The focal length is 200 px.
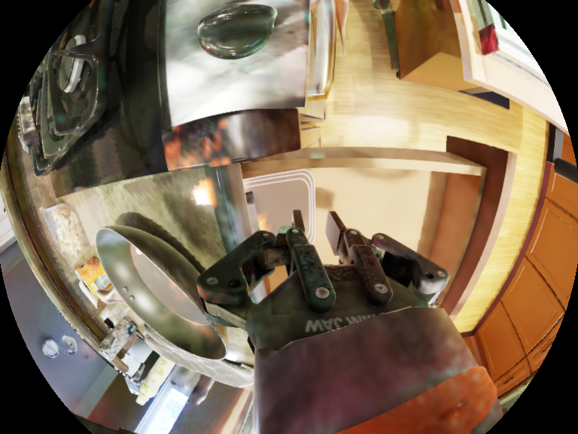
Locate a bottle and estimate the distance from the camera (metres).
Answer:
[150,386], 0.312 metres

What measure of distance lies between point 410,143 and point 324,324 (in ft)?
3.422

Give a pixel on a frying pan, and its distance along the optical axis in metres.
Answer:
[174, 315], 0.239 metres

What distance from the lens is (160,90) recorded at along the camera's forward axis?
0.104 meters

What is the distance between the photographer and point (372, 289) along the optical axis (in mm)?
75

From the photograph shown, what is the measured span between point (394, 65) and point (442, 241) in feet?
2.600

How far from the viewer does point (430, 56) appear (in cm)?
32.6

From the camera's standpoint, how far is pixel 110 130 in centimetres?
13.1

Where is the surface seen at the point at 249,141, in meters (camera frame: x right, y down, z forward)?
(-0.023, -0.045, 0.112)

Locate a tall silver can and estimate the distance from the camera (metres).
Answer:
(115, 336), 0.341 metres

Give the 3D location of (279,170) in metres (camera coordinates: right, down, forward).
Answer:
(-0.015, -0.072, 0.308)

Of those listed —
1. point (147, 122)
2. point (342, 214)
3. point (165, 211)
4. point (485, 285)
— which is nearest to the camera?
point (147, 122)

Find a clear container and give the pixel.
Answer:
[72, 247]

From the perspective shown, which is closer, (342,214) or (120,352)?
(342,214)

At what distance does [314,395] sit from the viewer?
2.8 centimetres

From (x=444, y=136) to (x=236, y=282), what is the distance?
113.7cm

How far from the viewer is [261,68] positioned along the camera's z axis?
11.0 centimetres

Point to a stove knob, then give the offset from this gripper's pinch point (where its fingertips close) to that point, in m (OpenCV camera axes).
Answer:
[222, 41], offset (-0.063, -0.114, -0.086)

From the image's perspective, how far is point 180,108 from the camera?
107mm

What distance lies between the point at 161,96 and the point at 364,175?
0.267 metres

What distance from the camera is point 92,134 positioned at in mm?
140

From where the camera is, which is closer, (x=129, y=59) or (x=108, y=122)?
(x=129, y=59)

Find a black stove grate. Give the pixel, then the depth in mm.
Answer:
(98, 114), 101 mm
